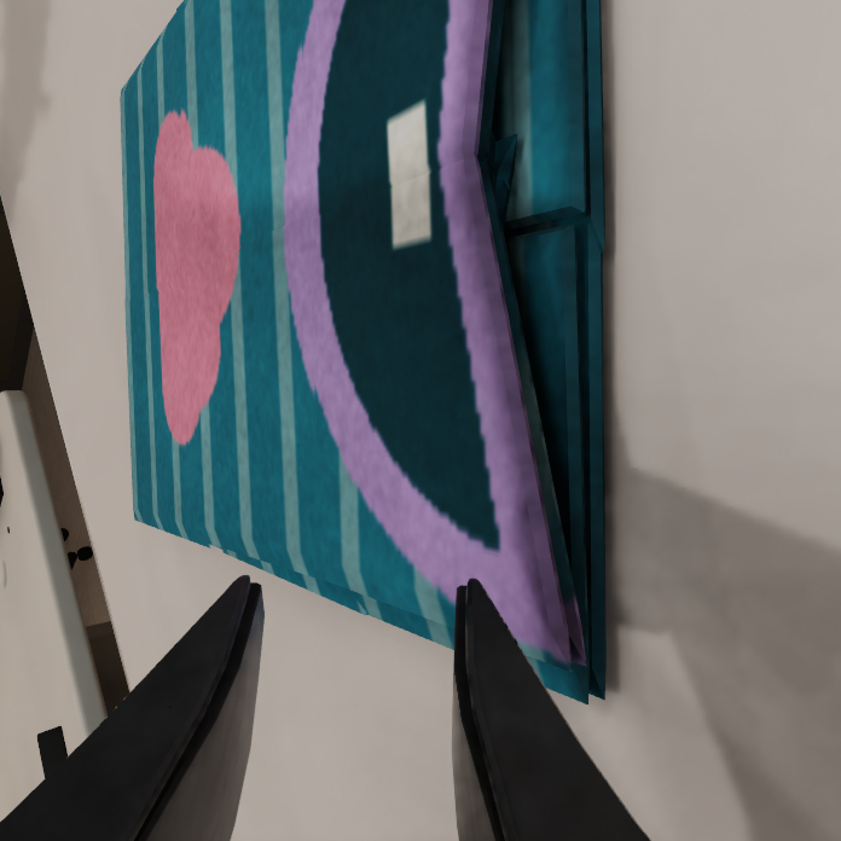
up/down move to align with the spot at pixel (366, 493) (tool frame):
2 cm down.
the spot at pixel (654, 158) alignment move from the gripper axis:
5 cm right and 5 cm up.
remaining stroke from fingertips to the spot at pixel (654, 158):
6 cm.
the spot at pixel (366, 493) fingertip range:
6 cm.
